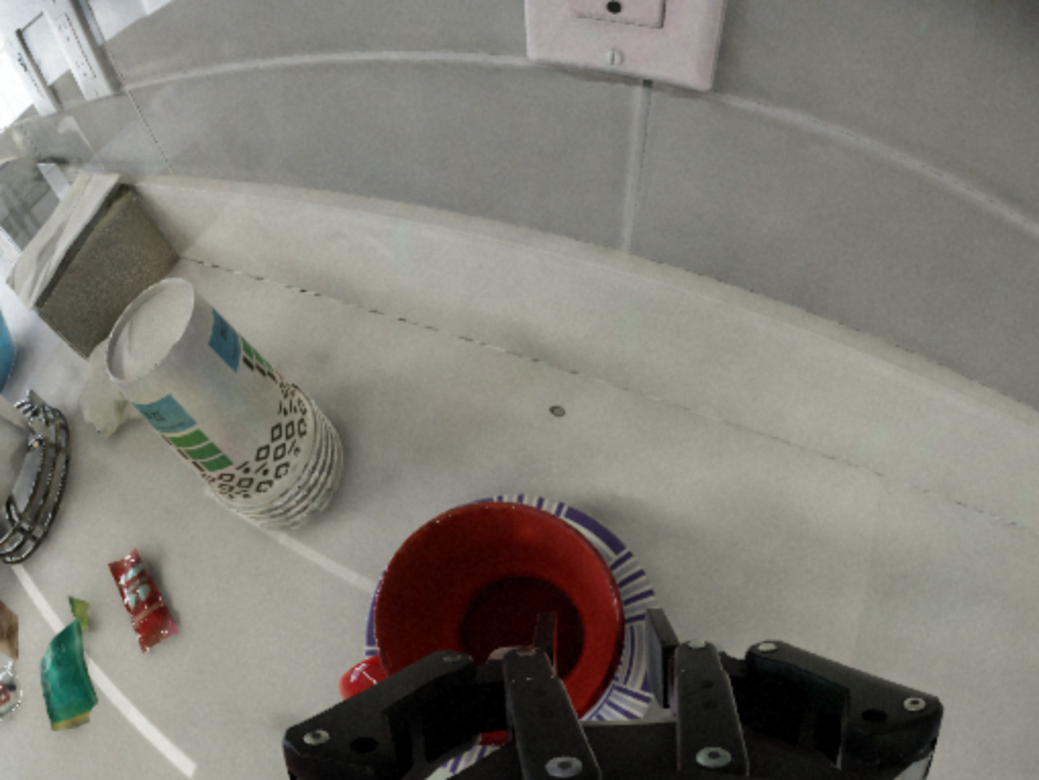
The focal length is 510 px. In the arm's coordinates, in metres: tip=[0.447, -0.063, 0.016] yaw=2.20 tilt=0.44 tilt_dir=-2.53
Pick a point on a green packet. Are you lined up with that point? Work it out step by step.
Green packet: at (68, 691)
Going straight down, the gripper lands at: (595, 640)
Error right in the image ≈ -0.388 m
Error up in the image ≈ -0.097 m
Image right, in the arm's axes = (cos(yaw), sin(yaw)) = (cos(2.20), sin(2.20)) = (-0.589, 0.808)
Image up, in the arm's axes = (-sin(yaw), cos(yaw)) = (-0.808, -0.589)
Move = error right × image right + error up × image up = -0.388 × (-0.589, 0.808) + (-0.097) × (-0.808, -0.589) = (0.307, -0.256) m
New position = tip + move = (0.447, -0.063) + (0.307, -0.256) = (0.754, -0.319) m
Distance to move = √(0.307² + (-0.256)²) = 0.400 m
Lined up (within 0.02 m)? 0.400 ≥ 0.02, so no
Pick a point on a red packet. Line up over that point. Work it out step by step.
Red packet: at (141, 613)
Going straight down, the gripper lands at: (595, 640)
Error right in the image ≈ -0.305 m
Error up in the image ≈ -0.017 m, ignoring height (the point only appears above the landing spot because of the viewpoint)
Image right, in the arm's axes = (cos(yaw), sin(yaw)) = (cos(2.20), sin(2.20)) = (-0.589, 0.808)
Image up, in the arm's axes = (-sin(yaw), cos(yaw)) = (-0.808, -0.589)
Move = error right × image right + error up × image up = -0.305 × (-0.589, 0.808) + (-0.017) × (-0.808, -0.589) = (0.193, -0.236) m
New position = tip + move = (0.447, -0.063) + (0.193, -0.236) = (0.640, -0.299) m
Distance to move = √(0.193² + (-0.236)²) = 0.305 m
Already lined up (within 0.02 m)? 0.305 ≥ 0.02, so no
